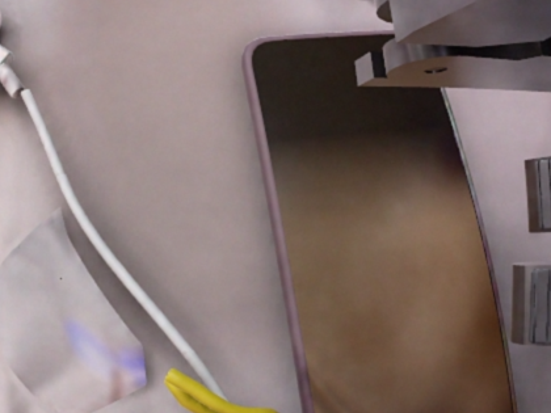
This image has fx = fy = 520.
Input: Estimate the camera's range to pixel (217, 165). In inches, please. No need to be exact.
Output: 7 in
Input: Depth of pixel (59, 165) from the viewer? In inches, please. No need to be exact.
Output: 6 in
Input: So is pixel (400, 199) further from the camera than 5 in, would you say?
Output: yes
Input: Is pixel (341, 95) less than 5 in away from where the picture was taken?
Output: no
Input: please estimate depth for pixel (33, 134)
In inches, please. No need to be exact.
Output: 7 in
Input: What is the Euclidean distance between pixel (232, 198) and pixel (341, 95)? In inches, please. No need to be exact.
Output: 2 in
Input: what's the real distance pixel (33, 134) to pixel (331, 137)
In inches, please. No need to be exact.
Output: 4 in
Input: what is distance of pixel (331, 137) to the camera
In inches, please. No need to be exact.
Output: 7 in
